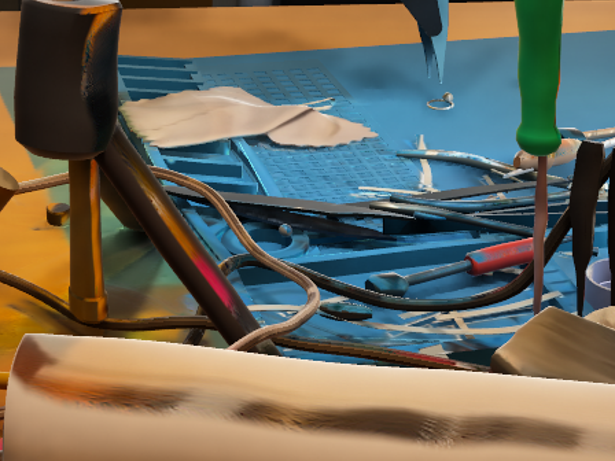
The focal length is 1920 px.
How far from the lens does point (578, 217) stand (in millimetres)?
657

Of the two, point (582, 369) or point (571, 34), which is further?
point (571, 34)

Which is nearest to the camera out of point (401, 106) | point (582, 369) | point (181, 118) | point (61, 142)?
point (582, 369)

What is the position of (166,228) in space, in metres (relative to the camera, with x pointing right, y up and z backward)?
(-0.047, 0.001, -0.637)

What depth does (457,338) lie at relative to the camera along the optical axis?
2.266 feet

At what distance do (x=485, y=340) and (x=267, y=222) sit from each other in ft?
0.41

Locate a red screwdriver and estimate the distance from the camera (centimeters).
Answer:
[501, 251], 73.0 centimeters

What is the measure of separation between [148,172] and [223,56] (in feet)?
1.10

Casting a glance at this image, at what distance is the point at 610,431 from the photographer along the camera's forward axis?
1.638 feet

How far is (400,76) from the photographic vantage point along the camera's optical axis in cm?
95.4

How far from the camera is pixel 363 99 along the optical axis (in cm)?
92.1

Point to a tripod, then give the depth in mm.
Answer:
(66, 44), 625 mm

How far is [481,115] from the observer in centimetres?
90.5

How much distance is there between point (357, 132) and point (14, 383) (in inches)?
16.33

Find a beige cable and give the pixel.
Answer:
(220, 206)

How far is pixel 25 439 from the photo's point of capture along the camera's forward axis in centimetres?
47.2

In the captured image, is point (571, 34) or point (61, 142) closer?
point (61, 142)

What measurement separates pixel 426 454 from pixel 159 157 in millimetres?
362

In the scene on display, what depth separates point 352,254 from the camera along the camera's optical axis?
2.417 ft

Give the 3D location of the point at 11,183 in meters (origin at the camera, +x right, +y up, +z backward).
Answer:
(-0.100, 0.016, -0.650)

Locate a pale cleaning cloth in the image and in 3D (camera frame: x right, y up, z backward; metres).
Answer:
(310, 129), at (0.002, 0.046, -0.870)
